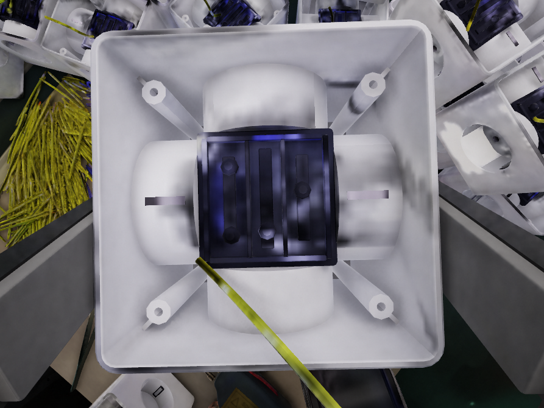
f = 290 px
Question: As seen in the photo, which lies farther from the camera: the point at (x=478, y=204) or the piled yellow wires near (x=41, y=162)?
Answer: The piled yellow wires near (x=41, y=162)

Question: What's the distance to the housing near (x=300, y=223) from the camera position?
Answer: About 7.9 cm

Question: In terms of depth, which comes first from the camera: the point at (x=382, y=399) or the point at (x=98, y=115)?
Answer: The point at (x=98, y=115)

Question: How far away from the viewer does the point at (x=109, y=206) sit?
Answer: About 6.6 cm

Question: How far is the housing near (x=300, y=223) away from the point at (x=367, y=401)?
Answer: About 15.6 cm

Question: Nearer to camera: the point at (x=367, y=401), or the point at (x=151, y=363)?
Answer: The point at (x=151, y=363)

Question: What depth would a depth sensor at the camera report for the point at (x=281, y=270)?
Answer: About 7.6 cm

